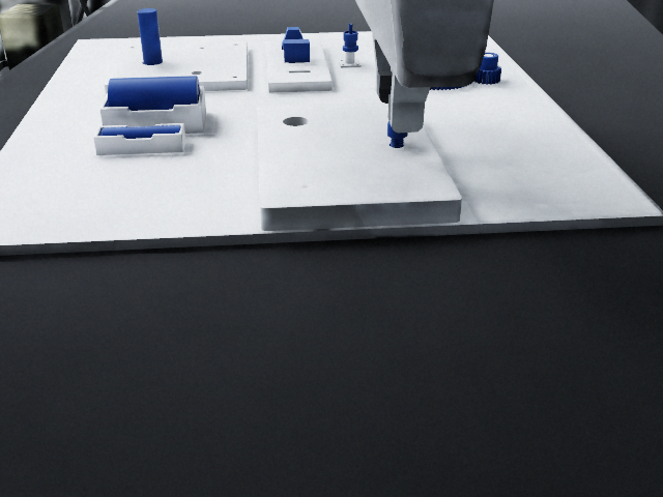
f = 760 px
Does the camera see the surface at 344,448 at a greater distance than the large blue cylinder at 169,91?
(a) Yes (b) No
b
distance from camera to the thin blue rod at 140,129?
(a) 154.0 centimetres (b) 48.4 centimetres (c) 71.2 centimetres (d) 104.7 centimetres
b
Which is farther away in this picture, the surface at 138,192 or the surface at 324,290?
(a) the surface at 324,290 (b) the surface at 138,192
b
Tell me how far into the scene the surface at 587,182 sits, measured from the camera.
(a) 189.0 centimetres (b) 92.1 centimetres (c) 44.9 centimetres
c
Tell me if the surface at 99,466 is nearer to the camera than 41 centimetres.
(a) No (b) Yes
b
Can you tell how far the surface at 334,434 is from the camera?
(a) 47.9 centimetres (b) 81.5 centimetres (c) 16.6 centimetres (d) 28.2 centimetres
d
